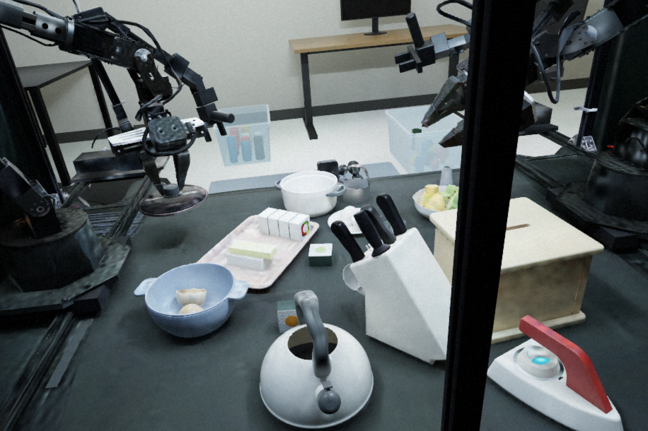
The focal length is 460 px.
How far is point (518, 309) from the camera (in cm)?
54.6
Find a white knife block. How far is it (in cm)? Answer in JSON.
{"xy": [414, 310], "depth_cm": 50.7}
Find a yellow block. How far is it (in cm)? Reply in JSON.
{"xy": [237, 248], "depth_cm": 73.4}
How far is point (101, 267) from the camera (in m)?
0.71
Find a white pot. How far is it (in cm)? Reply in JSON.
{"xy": [312, 186], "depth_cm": 96.2}
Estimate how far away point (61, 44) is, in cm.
61.6
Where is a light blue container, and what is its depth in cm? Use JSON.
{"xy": [154, 290], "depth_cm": 63.4}
